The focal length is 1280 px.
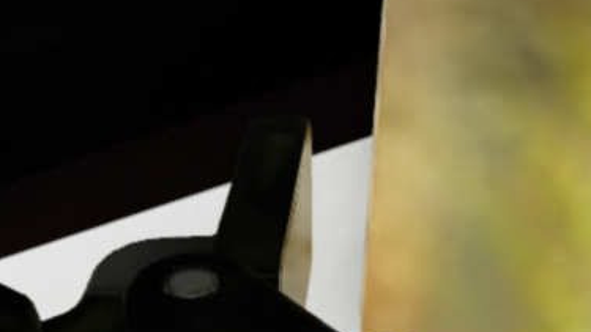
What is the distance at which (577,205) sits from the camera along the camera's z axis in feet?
0.69

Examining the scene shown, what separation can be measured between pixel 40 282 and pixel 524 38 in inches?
4.06

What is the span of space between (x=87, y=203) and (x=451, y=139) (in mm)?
75

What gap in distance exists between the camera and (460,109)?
8.02 inches

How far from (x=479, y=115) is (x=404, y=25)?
20 millimetres

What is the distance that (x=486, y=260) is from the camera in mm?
218

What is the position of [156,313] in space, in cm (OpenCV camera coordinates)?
(-1.2, 1.3, 10.9)

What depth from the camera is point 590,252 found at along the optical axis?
8.46 inches

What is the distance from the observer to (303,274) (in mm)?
148

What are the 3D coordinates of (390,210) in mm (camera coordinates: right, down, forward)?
(16, 7, 214)

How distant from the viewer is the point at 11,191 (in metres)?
0.26

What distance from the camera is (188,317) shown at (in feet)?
0.35

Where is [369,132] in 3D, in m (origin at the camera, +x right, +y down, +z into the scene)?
(0.013, -0.006, 0.223)

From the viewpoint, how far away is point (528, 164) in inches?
8.17

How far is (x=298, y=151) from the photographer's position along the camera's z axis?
144 mm
